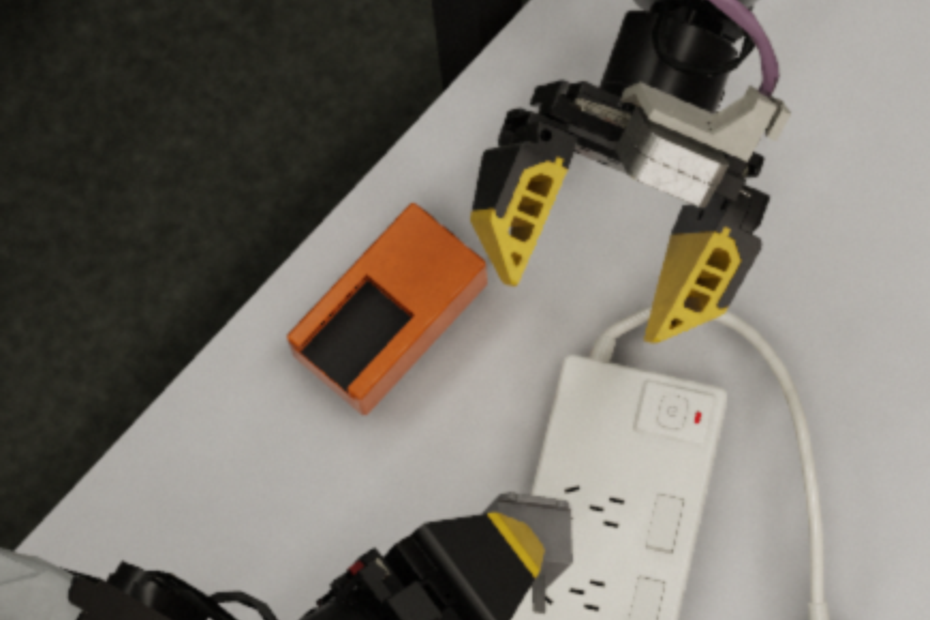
* **the orange box at (413, 302) physical width:** 0.2 feet
* **the orange box at (413, 302) camera depth:** 4.8 feet
* **approx. length of the orange box at (413, 302):** 0.3 feet
